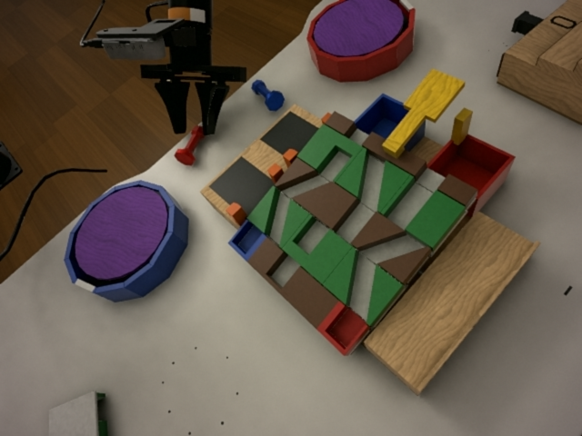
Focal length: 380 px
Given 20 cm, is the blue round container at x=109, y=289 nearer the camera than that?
No.
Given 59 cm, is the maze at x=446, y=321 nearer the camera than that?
Yes.
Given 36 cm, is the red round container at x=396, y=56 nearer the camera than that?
No.
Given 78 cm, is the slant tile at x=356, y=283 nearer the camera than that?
Yes.
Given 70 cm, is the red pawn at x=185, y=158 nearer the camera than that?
Yes.
